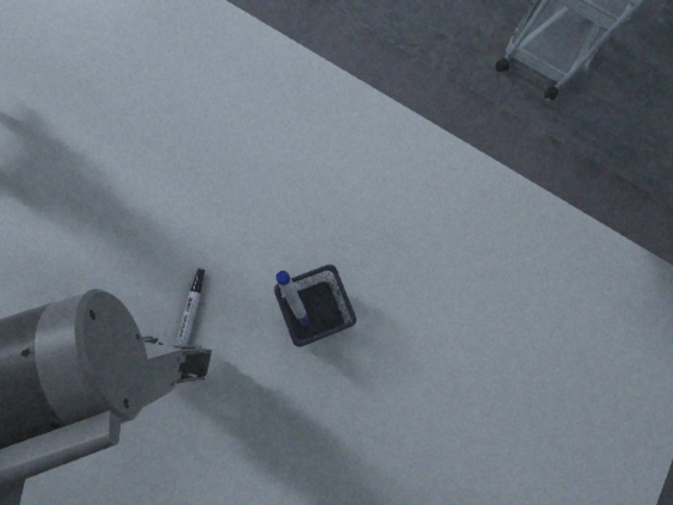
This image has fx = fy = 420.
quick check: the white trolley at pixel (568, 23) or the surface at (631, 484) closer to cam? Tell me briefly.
It looks like the surface at (631, 484) is nearer.
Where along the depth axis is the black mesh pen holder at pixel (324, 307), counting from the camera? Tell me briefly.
581 millimetres from the camera.
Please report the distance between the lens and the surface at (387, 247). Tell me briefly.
Maybe 612 millimetres.
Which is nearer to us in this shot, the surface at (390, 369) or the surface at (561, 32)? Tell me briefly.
The surface at (390, 369), I think.
